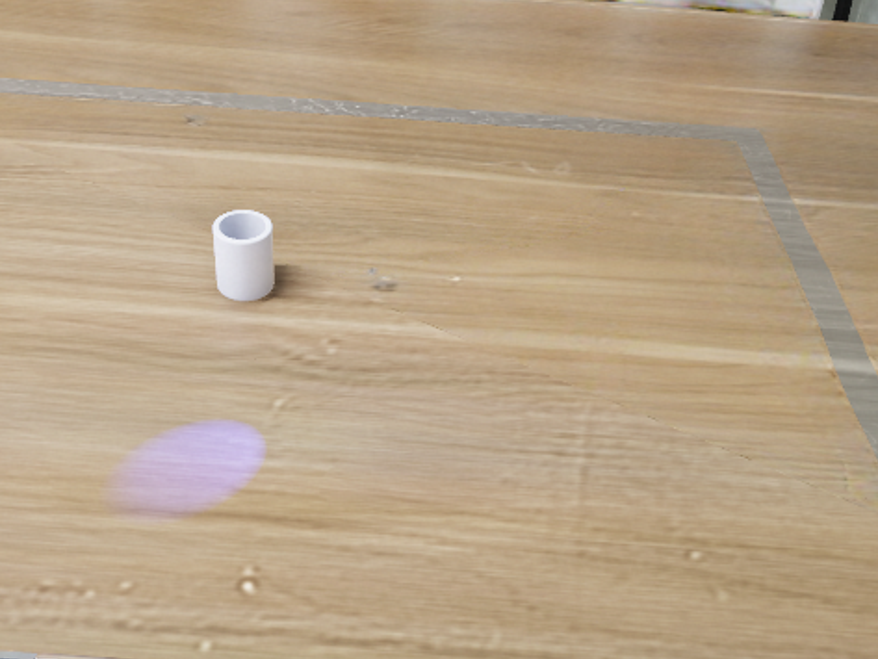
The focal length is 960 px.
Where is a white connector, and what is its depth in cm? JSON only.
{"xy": [238, 281], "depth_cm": 54.7}
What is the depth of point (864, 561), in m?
0.444
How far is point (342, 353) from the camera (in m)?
0.529
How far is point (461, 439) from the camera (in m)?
0.487
